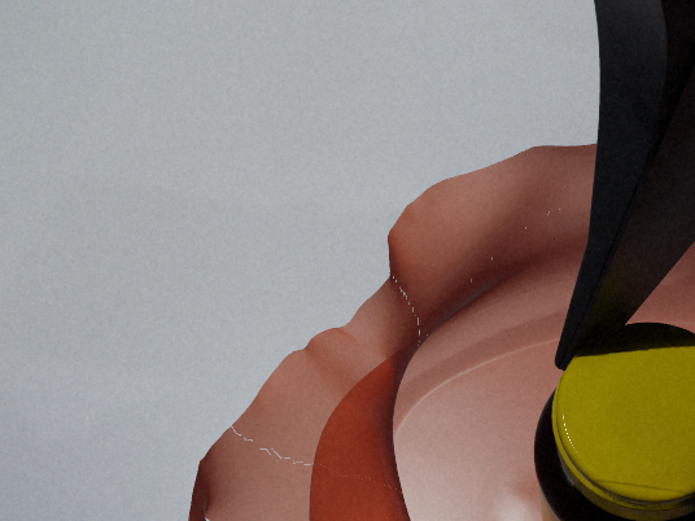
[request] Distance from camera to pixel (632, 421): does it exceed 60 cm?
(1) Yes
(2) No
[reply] 2
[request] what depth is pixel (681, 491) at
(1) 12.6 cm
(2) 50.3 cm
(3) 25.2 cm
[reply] 3
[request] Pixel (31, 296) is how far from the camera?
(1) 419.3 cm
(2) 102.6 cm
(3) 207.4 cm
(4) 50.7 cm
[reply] 4
